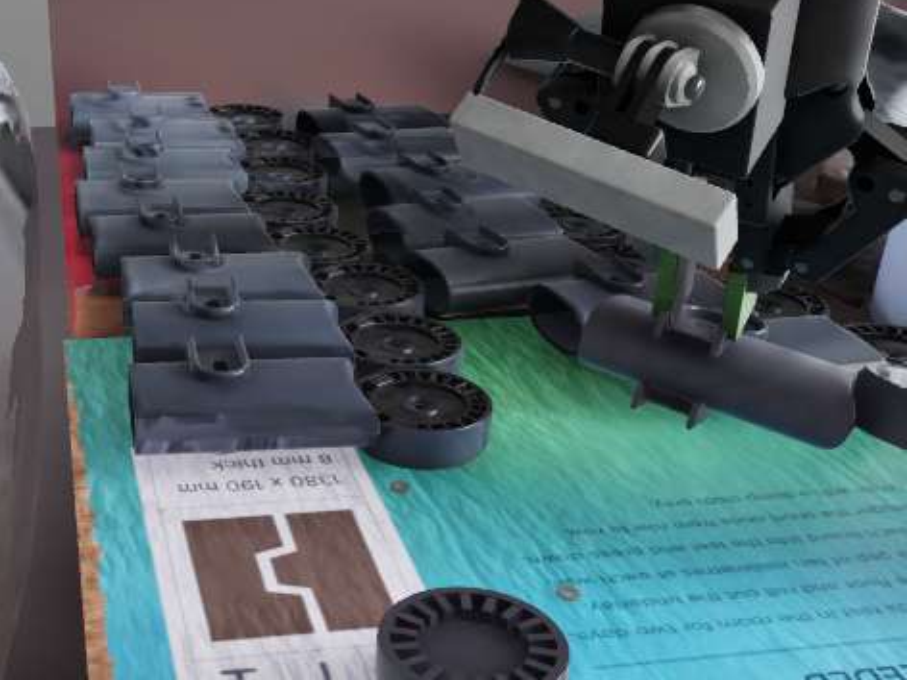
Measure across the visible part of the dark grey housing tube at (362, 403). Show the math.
True size: about 16.3 cm
Endpoints: (128, 391), (491, 411)
Apparent size = sqrt((491 - 128)^2 + (411 - 391)^2) = 364 px
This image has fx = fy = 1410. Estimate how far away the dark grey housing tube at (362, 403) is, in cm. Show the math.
Depth = focal length * true size / apparent size = 1410 * 16.3 / 364 = 63.1 cm
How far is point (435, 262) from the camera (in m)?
0.76
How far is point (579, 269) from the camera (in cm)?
75.4
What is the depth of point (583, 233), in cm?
87.5
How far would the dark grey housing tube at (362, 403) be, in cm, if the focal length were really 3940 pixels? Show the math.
Depth = focal length * true size / apparent size = 3940 * 16.3 / 364 = 176.4 cm
